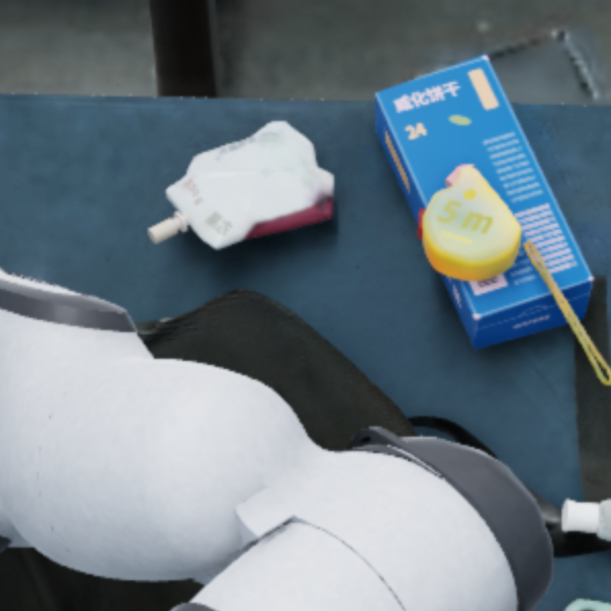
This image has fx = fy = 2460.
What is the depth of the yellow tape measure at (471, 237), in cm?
176.4
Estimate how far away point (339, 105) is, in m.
1.909
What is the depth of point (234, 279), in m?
1.826
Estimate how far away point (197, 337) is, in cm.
175.3
